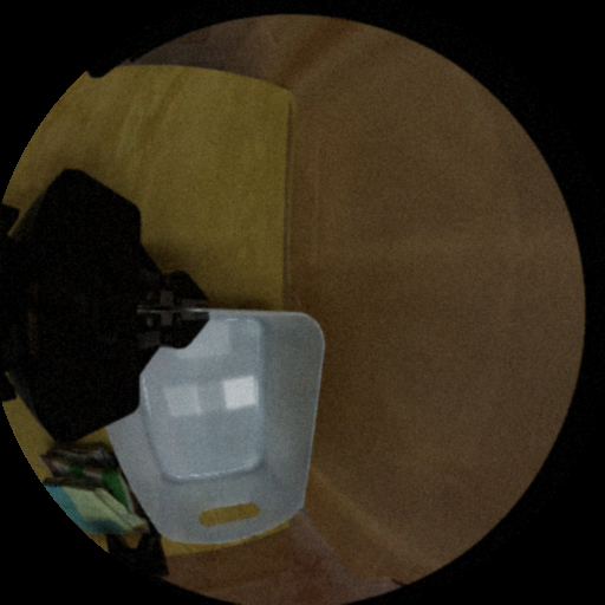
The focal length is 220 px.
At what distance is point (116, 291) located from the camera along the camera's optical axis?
0.056 meters

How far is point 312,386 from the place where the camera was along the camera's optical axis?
21.0 centimetres

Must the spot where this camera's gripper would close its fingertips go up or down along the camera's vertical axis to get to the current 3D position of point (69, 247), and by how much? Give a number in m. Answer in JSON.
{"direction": "up", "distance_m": 0.021}

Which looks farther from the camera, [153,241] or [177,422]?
[177,422]

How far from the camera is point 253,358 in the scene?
28.5 cm

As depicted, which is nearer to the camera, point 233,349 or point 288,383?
point 288,383

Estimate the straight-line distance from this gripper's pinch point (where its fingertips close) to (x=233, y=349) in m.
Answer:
0.127

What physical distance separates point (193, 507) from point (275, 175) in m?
0.497

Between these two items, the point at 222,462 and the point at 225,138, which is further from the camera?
the point at 222,462

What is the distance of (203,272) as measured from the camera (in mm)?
244

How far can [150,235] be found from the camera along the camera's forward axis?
204mm

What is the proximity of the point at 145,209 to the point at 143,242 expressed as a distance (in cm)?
4.1

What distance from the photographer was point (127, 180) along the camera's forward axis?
17.5cm

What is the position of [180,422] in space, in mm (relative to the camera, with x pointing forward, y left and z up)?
(232, 165, -162)

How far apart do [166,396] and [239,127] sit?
38.5 centimetres

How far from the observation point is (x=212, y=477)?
0.249 m

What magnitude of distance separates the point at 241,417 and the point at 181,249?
0.795ft

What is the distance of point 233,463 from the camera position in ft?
0.902

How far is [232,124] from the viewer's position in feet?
0.760

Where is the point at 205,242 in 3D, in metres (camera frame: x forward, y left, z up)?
(0.241, 0.118, 0.072)

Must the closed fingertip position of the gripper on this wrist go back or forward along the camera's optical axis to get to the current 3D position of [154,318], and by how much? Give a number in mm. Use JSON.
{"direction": "back", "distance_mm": 62}

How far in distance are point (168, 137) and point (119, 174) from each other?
79 millimetres

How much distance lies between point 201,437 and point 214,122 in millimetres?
451

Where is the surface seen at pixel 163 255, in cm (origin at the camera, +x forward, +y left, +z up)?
(21.6, 16.2, 5.4)

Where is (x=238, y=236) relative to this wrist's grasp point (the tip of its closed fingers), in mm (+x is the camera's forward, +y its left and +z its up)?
(107, -3, 89)
